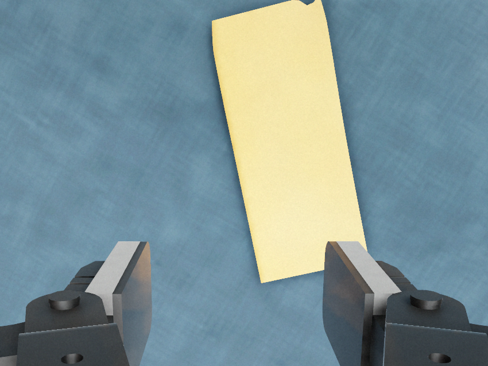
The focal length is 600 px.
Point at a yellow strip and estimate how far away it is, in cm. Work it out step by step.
Position in the image: (272, 58)
Opposite edges: (264, 7), (315, 271)
Apparent span = sqrt((315 - 264)^2 + (271 - 7)^2) = 269 px
Actual span ≈ 10.3 cm
Distance from the camera = focal length * actual span / apparent span = 600 * 10.3 / 269 = 23.0 cm
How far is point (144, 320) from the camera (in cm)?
13.2
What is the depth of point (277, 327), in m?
0.250
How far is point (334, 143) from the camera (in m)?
0.232
